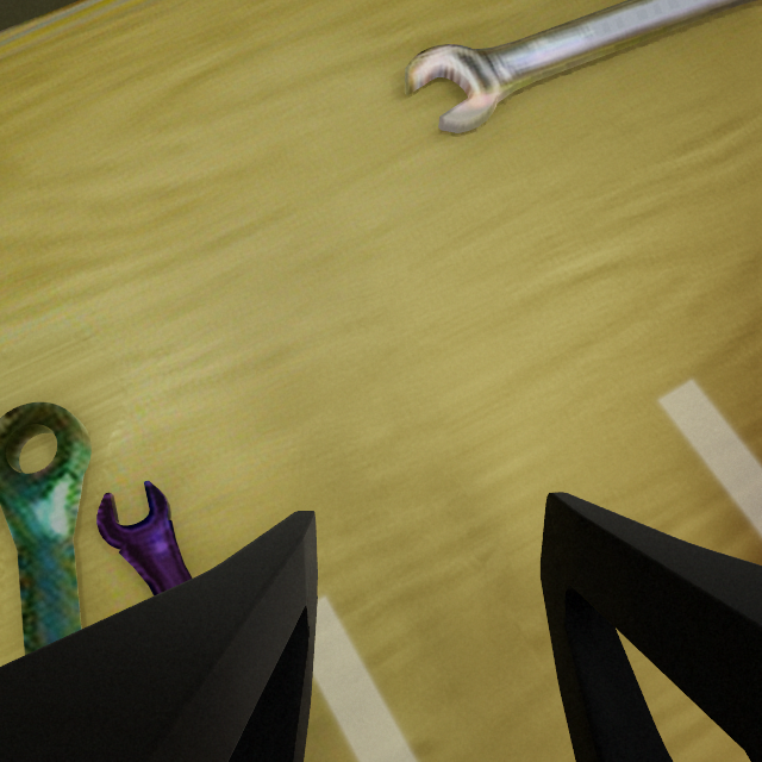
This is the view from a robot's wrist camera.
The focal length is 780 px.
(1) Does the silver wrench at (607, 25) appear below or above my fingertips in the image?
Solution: above
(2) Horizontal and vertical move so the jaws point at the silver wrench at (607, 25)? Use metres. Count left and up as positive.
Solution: [-0.06, 0.07]
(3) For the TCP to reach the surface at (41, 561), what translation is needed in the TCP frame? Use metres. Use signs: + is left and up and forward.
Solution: [0.09, -0.05, 0.06]
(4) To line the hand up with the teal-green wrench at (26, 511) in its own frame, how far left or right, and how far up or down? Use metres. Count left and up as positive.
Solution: [0.09, -0.04]
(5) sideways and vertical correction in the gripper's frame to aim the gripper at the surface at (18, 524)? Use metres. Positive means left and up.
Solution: [0.09, -0.04]
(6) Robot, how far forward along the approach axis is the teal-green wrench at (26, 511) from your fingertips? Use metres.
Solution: 0.07
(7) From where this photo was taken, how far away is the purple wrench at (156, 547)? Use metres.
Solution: 0.19
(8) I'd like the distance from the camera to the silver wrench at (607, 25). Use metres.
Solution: 0.25
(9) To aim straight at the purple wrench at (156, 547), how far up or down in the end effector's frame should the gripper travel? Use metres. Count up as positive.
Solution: -0.04
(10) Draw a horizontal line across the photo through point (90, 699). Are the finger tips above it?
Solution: yes
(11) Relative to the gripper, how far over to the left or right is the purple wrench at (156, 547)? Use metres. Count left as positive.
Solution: 0.06
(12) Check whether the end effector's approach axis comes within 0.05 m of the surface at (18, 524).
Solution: no
